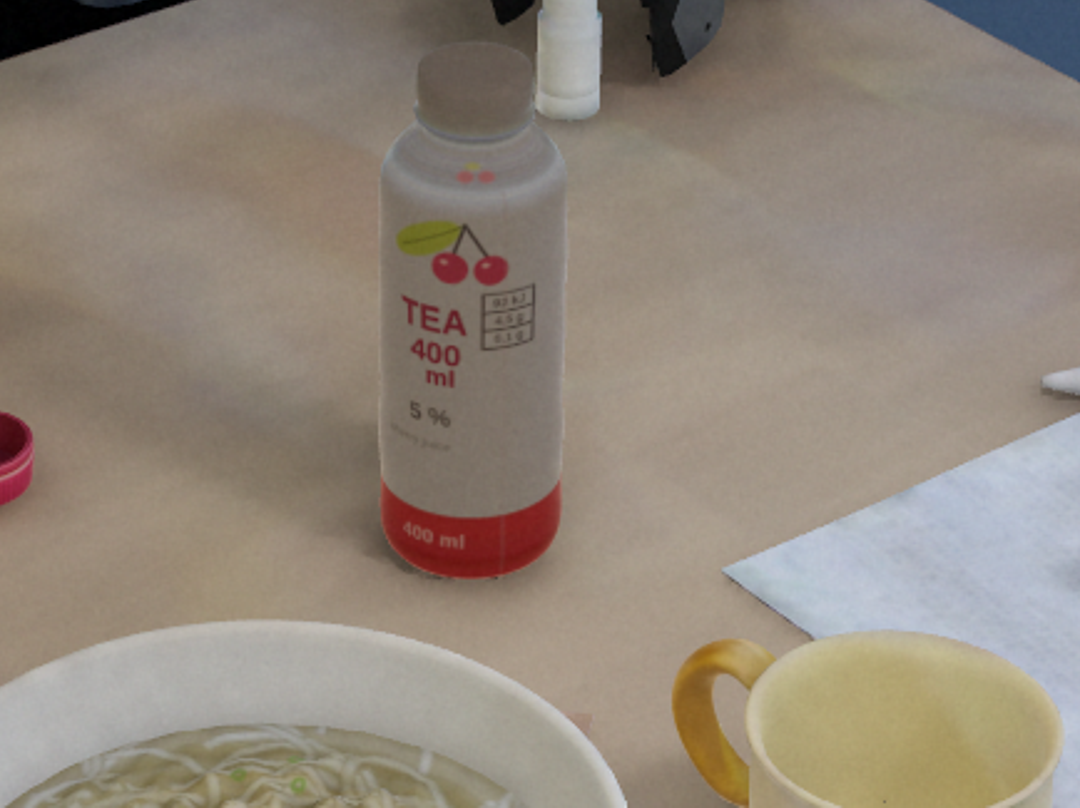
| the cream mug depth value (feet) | 4.2 |
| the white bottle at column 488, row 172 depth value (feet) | 4.4 |
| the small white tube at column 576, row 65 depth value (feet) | 5.6 |
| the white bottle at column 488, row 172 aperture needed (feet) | 0.2 |
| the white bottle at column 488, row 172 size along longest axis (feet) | 0.6 |
